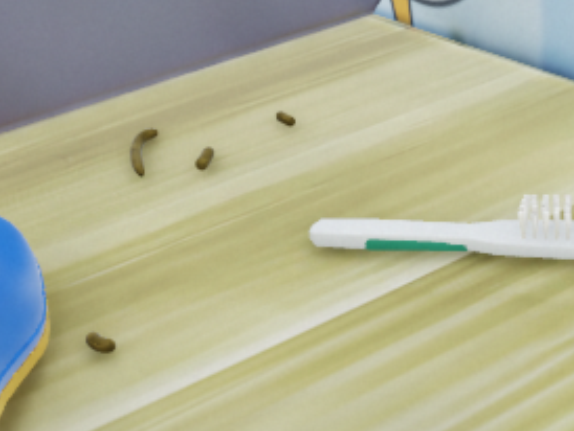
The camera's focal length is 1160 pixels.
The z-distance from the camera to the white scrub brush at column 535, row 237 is 23.0 in.
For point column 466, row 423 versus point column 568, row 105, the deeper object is point column 568, row 105.
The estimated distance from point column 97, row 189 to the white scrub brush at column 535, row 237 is 11.0 in.
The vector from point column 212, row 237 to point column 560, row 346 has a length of 8.4 in.
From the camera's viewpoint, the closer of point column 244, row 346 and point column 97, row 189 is point column 244, row 346.
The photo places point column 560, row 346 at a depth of 20.4 in.
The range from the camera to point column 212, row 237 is 25.5 in.
